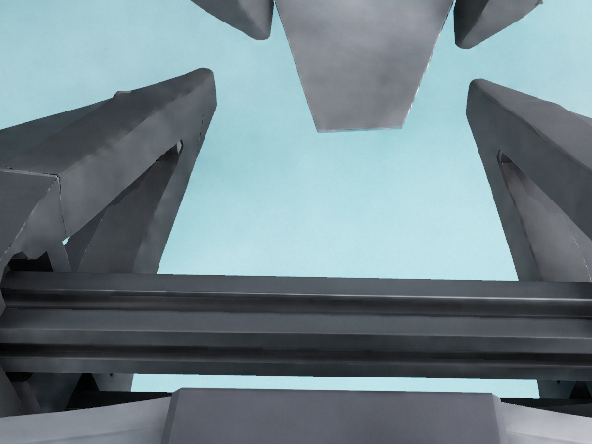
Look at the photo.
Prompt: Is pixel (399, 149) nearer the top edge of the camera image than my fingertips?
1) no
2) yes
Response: 1

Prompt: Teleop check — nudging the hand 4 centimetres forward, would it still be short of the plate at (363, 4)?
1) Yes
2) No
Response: 2

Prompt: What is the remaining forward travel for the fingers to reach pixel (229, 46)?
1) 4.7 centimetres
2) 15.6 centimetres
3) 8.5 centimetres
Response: 3

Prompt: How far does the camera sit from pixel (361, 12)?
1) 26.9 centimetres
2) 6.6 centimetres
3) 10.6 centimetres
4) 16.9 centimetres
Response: 4

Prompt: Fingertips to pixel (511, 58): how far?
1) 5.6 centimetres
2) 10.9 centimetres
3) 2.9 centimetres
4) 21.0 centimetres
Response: 2

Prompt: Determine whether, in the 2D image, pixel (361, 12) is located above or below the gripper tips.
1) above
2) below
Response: 1

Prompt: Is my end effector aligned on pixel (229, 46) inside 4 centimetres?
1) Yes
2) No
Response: 2

